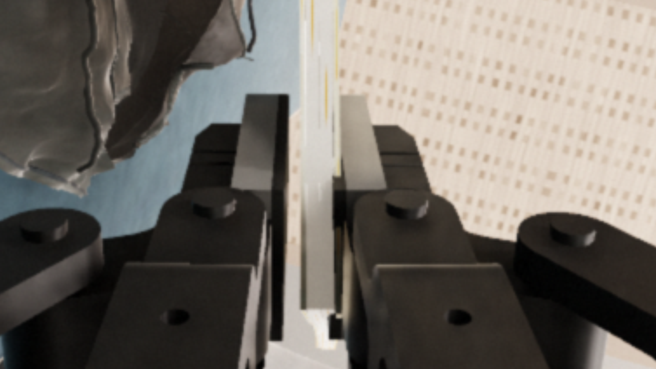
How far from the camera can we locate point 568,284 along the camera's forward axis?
0.348 feet

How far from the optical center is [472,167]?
4.382 ft

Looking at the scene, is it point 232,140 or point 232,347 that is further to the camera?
point 232,140

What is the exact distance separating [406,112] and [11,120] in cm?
108.3

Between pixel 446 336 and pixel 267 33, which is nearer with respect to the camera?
pixel 446 336

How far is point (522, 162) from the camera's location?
132.0 cm

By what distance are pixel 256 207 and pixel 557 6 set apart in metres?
1.21

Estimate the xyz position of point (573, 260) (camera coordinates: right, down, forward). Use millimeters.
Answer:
(26, 8, 107)

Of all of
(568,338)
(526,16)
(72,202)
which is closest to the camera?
(568,338)

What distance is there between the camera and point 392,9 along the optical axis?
1.30 meters

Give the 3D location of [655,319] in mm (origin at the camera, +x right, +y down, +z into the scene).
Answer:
(32, 13, 98)

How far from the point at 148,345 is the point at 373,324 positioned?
0.082ft

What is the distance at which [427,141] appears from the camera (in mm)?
1339

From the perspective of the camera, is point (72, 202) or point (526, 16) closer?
point (72, 202)

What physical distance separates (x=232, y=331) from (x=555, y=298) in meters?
0.04

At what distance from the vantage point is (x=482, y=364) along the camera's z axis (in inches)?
3.21

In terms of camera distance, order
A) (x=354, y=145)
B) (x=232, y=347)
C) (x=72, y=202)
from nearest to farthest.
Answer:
(x=232, y=347) → (x=354, y=145) → (x=72, y=202)

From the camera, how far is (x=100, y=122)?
292 millimetres

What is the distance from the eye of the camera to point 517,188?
4.366 ft

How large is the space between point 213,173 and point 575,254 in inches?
2.02

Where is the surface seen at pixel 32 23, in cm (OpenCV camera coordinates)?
(-7.3, -4.0, 24.7)

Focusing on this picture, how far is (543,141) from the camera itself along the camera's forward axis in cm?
130.8

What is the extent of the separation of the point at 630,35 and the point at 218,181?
1.20 meters
